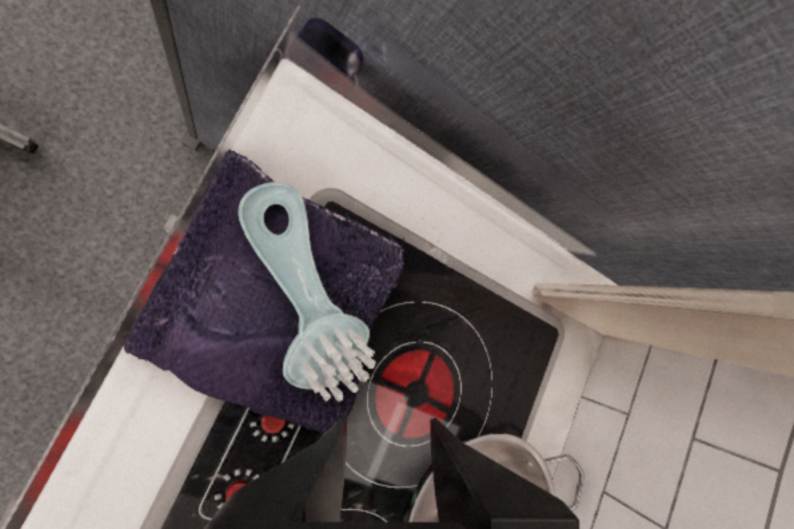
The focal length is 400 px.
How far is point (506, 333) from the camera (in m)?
0.257
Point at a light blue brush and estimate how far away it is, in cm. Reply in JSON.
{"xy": [315, 342], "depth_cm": 17.7}
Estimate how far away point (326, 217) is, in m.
0.195
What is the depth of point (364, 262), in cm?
20.3
